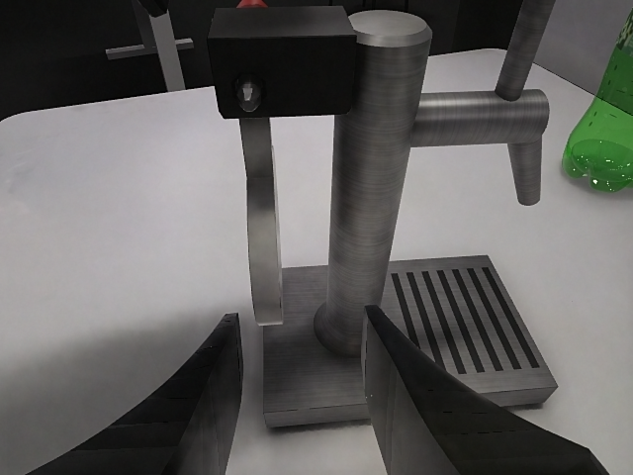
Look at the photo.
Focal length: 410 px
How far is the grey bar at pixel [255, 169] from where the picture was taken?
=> Approximately 13.5 cm.
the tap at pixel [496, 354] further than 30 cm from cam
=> No.
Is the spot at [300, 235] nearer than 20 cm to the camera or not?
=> No.
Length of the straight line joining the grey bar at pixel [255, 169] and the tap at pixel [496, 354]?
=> It comes to 14.9 cm.
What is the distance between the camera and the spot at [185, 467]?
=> Close to 5.5 cm.
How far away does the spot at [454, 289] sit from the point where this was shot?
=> Close to 23.0 cm.
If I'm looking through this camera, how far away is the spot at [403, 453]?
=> 8.0 cm from the camera.
